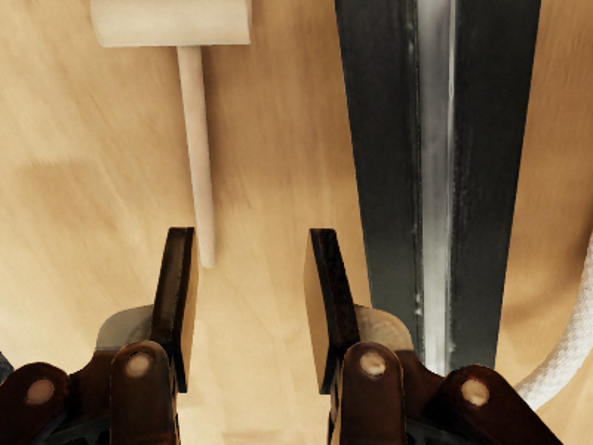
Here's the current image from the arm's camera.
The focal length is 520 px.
what is distance of the spot at pixel column 17, row 438 to the camera
0.088 metres
How far is the white rope @ column 565, row 359 from where the picture was taken?
0.335 metres
For this image, determine the depth of the spot at pixel column 0, row 117.
0.257 metres
Find the distance between the spot at pixel column 372, row 411 and the camera.
0.098 metres
Find the depth of the spot at pixel column 116, row 116.
0.261 metres
